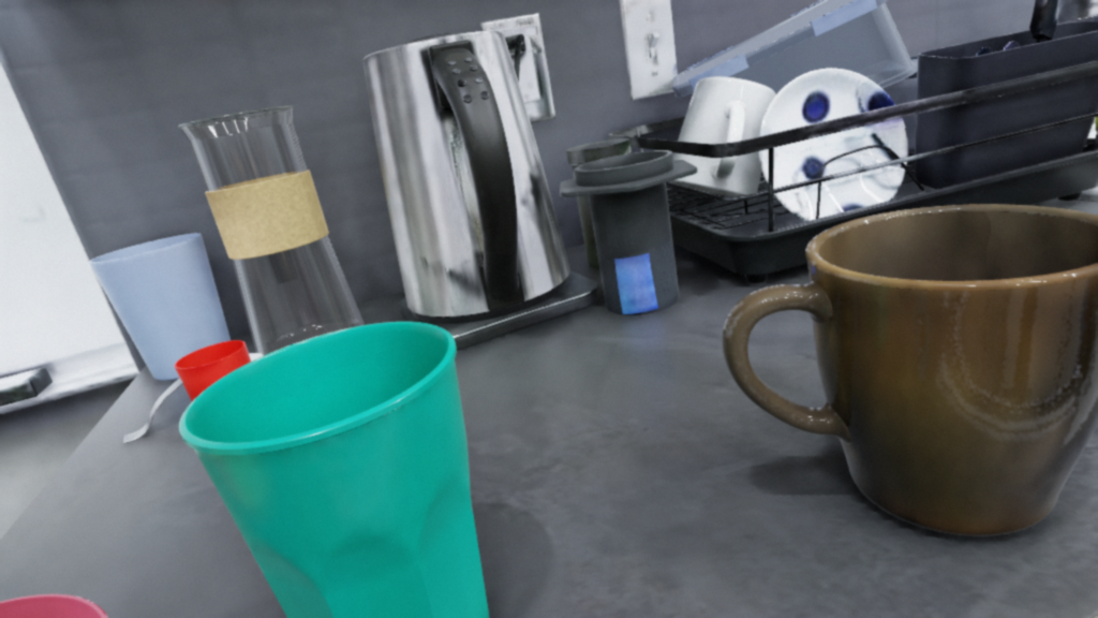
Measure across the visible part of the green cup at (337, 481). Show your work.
Actual size ~ 7.4 cm
Endpoints: (219, 496), (468, 466)
Apparent size = sqrt((468 - 219)**2 + (496 - 466)**2) = 251 px
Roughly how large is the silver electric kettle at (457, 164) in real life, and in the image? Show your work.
Actual size ~ 22.1 cm
Endpoints: (426, 36), (496, 317)
Apparent size = sqrt((496 - 426)**2 + (317 - 36)**2) = 290 px
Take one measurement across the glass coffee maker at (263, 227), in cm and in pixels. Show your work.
Actual size ~ 8.4 cm
Endpoints: (223, 241), (321, 208)
Apparent size = sqrt((321 - 223)**2 + (241 - 208)**2) = 103 px
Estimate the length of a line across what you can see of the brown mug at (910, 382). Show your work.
Actual size ~ 12.9 cm
Endpoints: (910, 209), (910, 522)
Apparent size = 522 - 209 = 313 px
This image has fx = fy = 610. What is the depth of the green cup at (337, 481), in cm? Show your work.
Depth = focal length * actual size / apparent size = 610 * 7.4 / 251 = 18.0 cm
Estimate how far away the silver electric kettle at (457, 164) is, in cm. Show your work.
Depth = focal length * actual size / apparent size = 610 * 22.1 / 290 = 46.5 cm
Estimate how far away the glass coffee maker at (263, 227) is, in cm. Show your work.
Depth = focal length * actual size / apparent size = 610 * 8.4 / 103 = 49.7 cm
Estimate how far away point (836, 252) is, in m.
0.260
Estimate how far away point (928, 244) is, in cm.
26.5
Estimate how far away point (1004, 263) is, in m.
0.251
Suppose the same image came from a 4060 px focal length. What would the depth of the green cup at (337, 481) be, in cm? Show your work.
Depth = focal length * actual size / apparent size = 4060 * 7.4 / 251 = 119.7 cm
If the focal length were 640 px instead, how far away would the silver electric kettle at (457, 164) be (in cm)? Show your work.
Depth = focal length * actual size / apparent size = 640 * 22.1 / 290 = 48.8 cm
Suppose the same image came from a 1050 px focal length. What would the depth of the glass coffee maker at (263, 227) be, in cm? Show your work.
Depth = focal length * actual size / apparent size = 1050 * 8.4 / 103 = 85.6 cm
